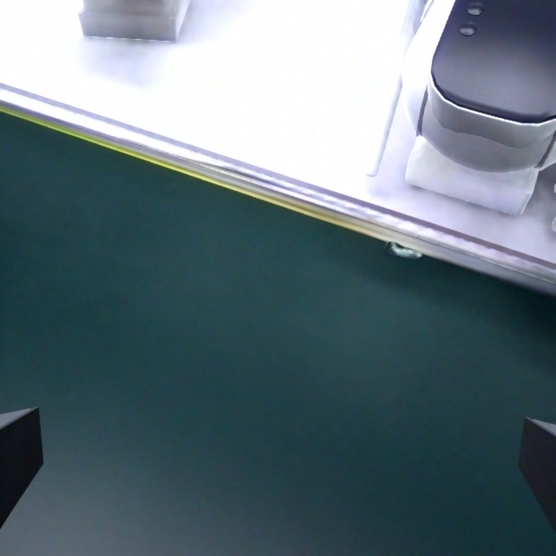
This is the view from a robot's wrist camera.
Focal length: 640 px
Pixel x=99, y=126 is on the left or the right of the end effector?
[1] left
[2] right
=> [1] left
How far above or below the gripper's pointing line does pixel x=458, y=116 sit in the in-hand camera?
[1] down by 6 cm
[2] up by 6 cm
=> [2] up by 6 cm
Measure how far pixel x=99, y=126 sits above or below the gripper's centerline in the wrist view.
[1] up by 4 cm
[2] down by 4 cm
=> [1] up by 4 cm
By how much, and which way, is pixel x=375, y=342 off to the side of the gripper?
[1] right by 6 cm
[2] left by 6 cm
=> [1] right by 6 cm
Looking at the gripper, is pixel x=458, y=116 off to its left or its right?
[1] right
[2] left
=> [1] right
Estimate how far from the lens pixel x=458, y=116 is.
[1] 13 cm
[2] 26 cm
=> [2] 26 cm
